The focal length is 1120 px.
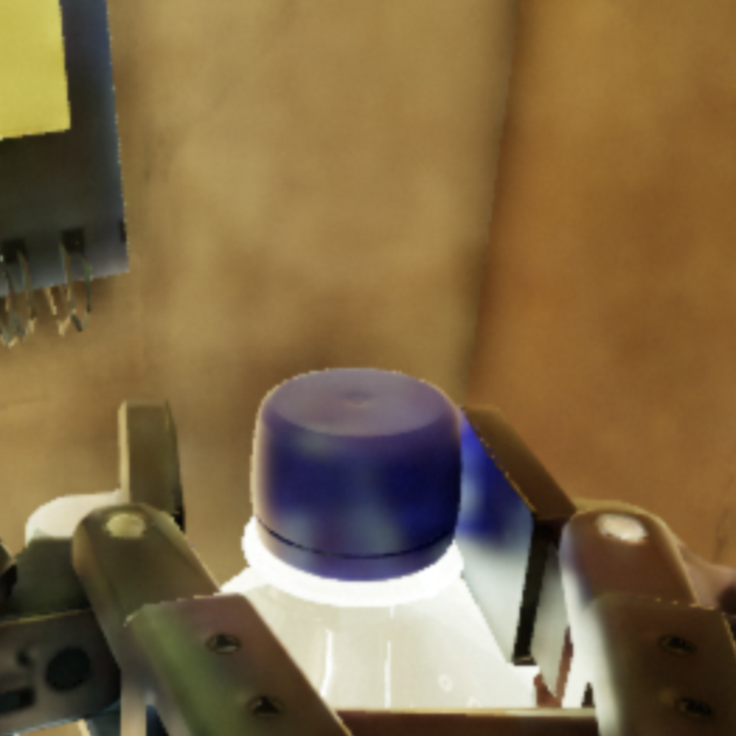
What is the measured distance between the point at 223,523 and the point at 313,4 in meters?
0.086

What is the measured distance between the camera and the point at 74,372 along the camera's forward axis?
169 millimetres

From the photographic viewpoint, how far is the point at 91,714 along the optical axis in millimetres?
121

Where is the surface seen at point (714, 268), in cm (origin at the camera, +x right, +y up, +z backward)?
(4.6, 1.3, -16.4)

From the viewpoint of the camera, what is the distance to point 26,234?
14.7 centimetres

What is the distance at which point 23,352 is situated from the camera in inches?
6.42

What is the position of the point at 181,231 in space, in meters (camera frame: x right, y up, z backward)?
(-0.029, 0.021, -0.171)

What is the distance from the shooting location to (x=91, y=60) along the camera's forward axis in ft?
0.473

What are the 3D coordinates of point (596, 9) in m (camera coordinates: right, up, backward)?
(0.032, 0.053, -0.178)

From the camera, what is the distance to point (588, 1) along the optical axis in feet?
0.588

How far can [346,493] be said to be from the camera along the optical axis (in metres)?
0.151

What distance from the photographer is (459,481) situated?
0.162m

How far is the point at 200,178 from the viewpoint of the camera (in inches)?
6.71
